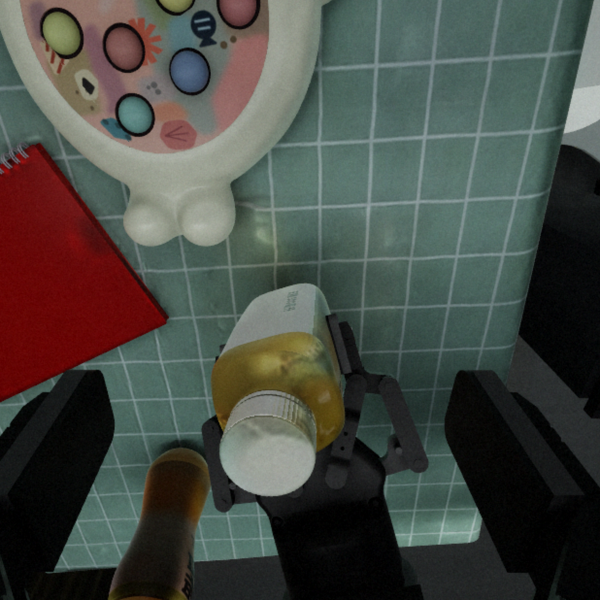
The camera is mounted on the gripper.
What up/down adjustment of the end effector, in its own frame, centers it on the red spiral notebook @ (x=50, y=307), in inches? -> down: 4.2
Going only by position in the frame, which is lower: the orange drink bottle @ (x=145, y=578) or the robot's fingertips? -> the orange drink bottle @ (x=145, y=578)
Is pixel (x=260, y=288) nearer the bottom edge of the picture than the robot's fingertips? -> no
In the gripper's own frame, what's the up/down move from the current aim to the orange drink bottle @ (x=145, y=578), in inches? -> down: 10.8
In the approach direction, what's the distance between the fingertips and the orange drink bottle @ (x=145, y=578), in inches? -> 4.0
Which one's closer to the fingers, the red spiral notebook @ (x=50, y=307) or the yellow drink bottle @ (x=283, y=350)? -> yellow drink bottle
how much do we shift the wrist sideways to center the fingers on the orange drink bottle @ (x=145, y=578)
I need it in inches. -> left: 4.2
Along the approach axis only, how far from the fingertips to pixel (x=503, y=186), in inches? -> 10.1
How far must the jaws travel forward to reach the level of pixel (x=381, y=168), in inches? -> 10.1
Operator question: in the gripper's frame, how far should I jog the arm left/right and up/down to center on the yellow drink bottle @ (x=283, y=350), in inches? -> right: 0.1, down: 1.8
